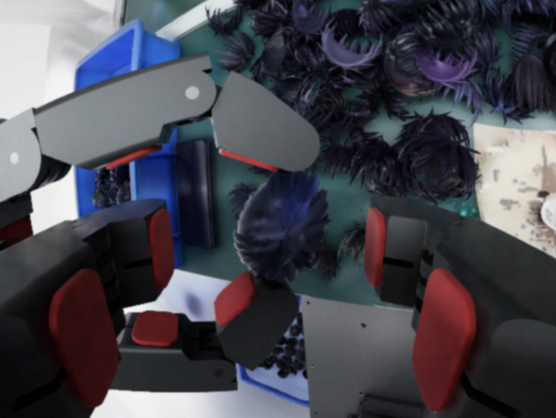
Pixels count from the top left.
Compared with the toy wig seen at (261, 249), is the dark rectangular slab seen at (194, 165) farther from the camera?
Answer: yes
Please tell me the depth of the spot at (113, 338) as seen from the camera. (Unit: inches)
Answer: 3.0
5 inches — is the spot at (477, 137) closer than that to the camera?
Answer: no
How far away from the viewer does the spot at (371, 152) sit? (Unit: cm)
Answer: 25.3
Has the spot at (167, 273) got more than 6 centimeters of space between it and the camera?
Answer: yes
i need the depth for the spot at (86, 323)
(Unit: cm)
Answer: 6.1
